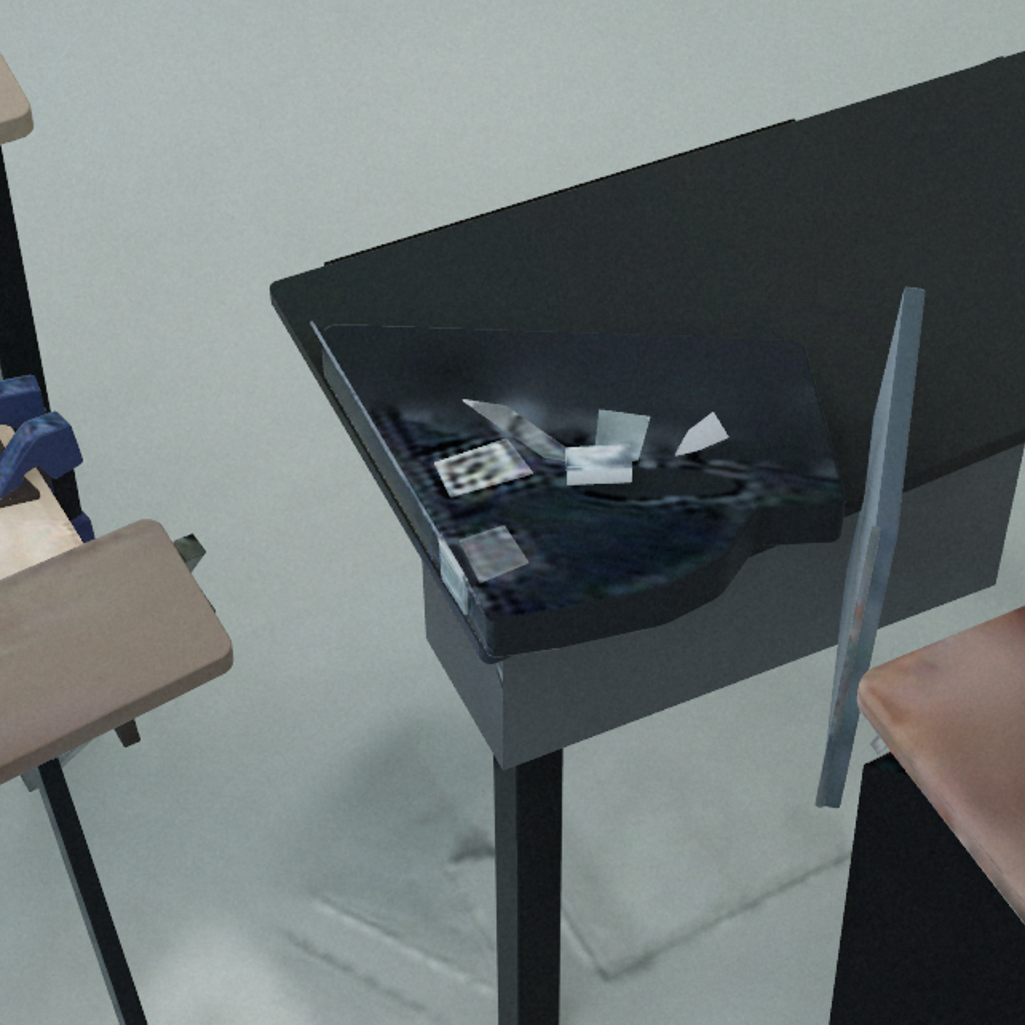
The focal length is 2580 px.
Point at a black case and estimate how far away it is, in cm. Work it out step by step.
Location: (526, 470)
Edges: (391, 488), (844, 505)
Size in pixels = √((844 − 391)² + (505 − 488)²) = 453 px
Real size ≈ 31.0 cm
Depth = focal length × real size ÷ size in pixels = 2580 × 31.0 ÷ 453 = 176.6 cm
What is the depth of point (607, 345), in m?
1.864
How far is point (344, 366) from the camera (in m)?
1.853
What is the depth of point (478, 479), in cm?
177.2
